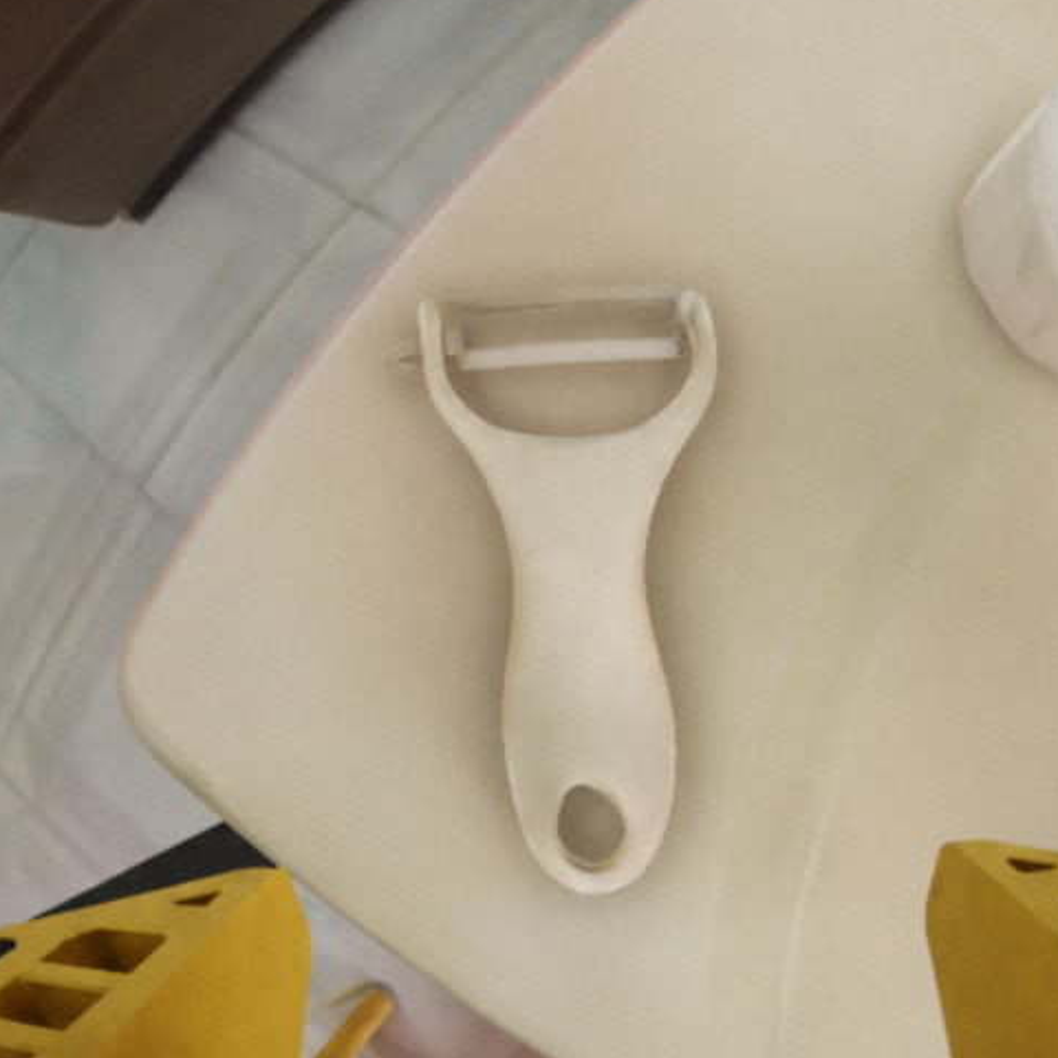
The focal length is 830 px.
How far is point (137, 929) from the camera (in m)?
0.068
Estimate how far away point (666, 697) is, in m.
0.154
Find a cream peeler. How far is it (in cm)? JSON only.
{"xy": [583, 618], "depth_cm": 15.1}
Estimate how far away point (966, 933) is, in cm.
8.3
